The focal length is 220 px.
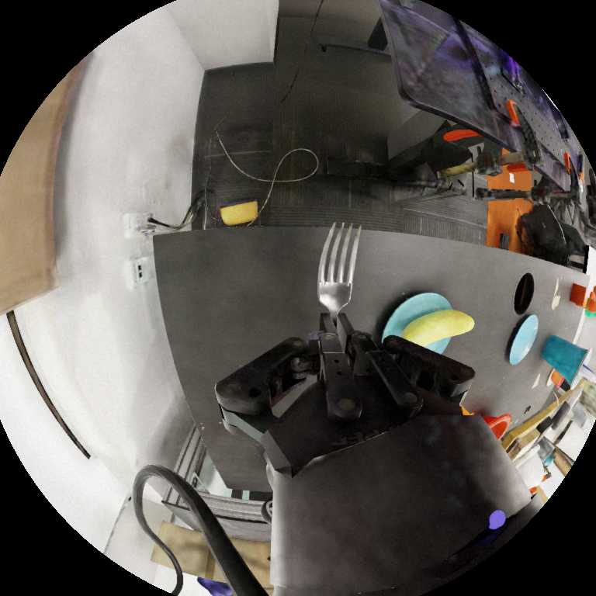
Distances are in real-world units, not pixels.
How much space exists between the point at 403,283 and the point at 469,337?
0.481ft

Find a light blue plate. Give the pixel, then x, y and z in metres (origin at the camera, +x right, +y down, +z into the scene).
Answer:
(520, 340), at (0.401, 0.076, 0.250)

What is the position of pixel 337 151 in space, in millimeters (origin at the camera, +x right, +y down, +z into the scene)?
(170, -634, 808)

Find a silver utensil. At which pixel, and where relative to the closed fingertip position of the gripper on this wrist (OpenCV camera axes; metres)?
(334,295), offset (0.001, -0.023, -0.008)

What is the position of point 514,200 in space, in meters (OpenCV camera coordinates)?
(1.417, -0.638, 0.853)

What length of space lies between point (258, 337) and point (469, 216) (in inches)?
50.30

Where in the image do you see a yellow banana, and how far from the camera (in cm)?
(421, 331), 19.6 cm

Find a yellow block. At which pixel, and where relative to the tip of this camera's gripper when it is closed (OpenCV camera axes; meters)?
(251, 207), offset (-0.210, -0.376, 0.636)

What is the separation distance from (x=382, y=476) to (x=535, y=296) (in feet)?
1.484

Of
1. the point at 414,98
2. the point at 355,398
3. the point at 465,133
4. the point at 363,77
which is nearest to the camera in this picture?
the point at 355,398

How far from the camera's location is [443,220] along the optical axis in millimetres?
905

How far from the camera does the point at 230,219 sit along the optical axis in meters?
0.819

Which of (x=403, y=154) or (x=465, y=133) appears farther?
(x=403, y=154)

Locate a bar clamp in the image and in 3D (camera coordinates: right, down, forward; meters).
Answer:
[484, 164], at (0.299, -0.213, 0.219)

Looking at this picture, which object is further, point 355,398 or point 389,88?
point 389,88

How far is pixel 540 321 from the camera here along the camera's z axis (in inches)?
9.77

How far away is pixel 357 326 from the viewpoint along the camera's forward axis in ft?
0.741

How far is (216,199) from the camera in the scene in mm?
851

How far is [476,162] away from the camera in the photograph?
0.235 meters

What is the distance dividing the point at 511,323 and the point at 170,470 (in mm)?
433

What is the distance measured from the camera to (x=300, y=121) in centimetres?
75.8

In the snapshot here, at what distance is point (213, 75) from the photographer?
0.639 metres
